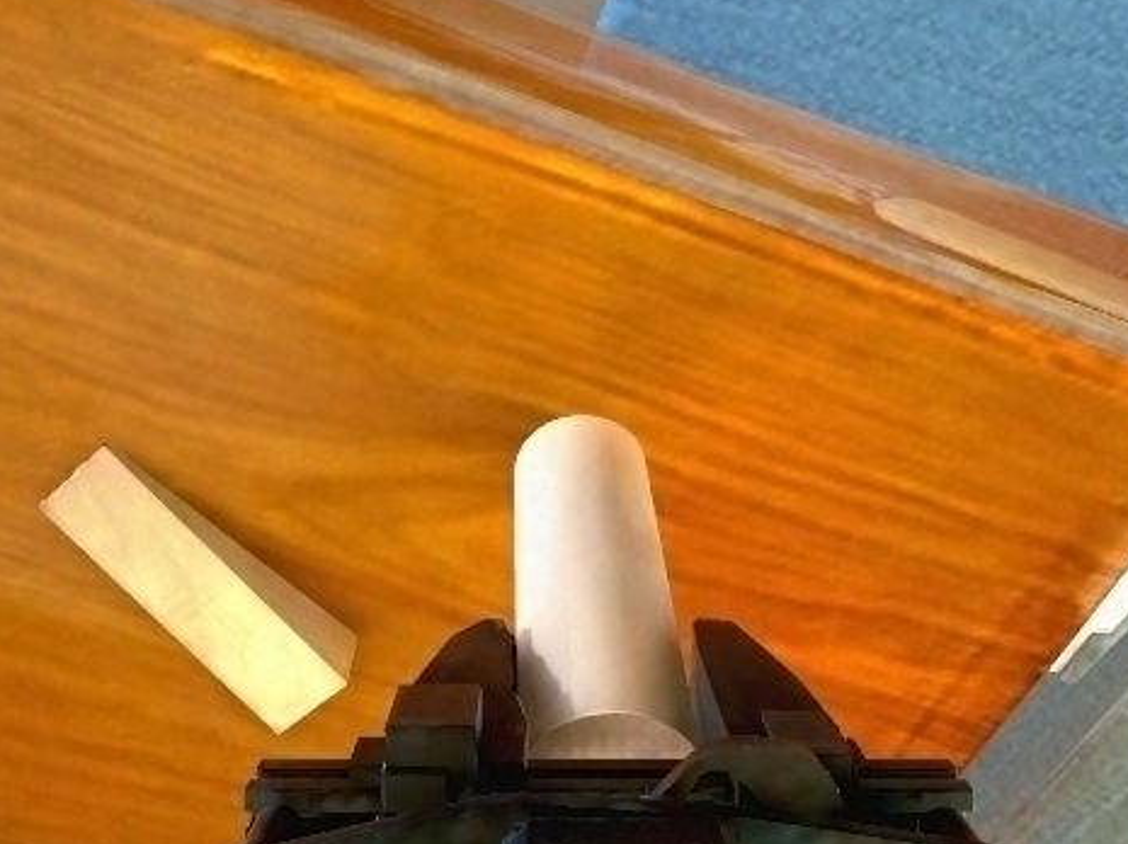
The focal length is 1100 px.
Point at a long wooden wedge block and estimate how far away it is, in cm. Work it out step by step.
Location: (163, 561)
Opposite edges: (82, 463), (329, 697)
Size in the image = √((329 − 82)² + (697 − 463)²) = 340 px
Real size ≈ 9.2 cm
Depth = focal length × real size ÷ size in the image = 1100 × 9.2 ÷ 340 = 29.8 cm
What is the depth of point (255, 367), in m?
0.279
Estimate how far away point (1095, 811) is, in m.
0.480
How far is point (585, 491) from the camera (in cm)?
21.9
